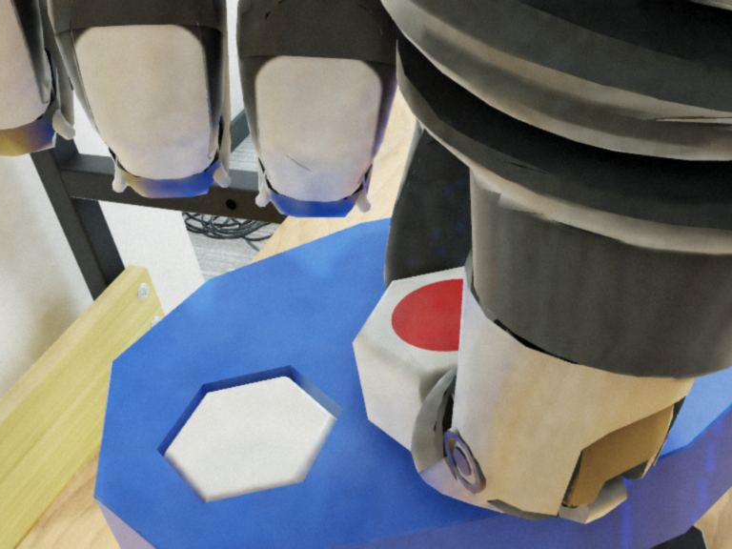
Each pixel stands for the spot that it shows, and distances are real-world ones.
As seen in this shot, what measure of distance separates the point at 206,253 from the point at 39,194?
40.48 inches

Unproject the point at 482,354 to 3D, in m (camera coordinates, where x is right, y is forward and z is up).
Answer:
(0.009, 0.069, -0.006)

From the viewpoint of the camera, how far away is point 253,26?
6.9cm

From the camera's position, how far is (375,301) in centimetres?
14.7

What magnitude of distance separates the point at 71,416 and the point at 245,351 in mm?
491

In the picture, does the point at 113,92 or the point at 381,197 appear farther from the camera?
the point at 381,197

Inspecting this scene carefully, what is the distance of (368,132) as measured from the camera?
3.15 inches

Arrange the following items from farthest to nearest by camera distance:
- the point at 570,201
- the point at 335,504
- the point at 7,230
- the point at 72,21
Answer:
1. the point at 7,230
2. the point at 335,504
3. the point at 72,21
4. the point at 570,201

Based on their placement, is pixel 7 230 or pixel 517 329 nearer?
pixel 517 329

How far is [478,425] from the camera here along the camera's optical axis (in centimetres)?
7.4

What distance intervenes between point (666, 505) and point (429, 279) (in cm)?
4.1

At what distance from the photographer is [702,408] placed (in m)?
0.12

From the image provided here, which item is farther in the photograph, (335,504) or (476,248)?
(335,504)

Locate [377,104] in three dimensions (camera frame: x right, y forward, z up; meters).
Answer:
(0.001, 0.077, 0.014)

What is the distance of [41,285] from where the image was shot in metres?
0.64

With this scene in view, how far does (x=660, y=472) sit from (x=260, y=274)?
0.07 m

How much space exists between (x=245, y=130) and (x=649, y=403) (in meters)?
1.95

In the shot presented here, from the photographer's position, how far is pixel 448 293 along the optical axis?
11.5cm

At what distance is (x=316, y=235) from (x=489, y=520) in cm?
16.8

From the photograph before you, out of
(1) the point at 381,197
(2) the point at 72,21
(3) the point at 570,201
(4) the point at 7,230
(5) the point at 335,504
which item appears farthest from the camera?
(4) the point at 7,230

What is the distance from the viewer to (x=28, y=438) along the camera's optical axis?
1.844 feet

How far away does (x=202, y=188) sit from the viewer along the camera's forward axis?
10.1cm

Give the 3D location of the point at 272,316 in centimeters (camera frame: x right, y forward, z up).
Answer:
(-1.5, 14.8, -0.7)
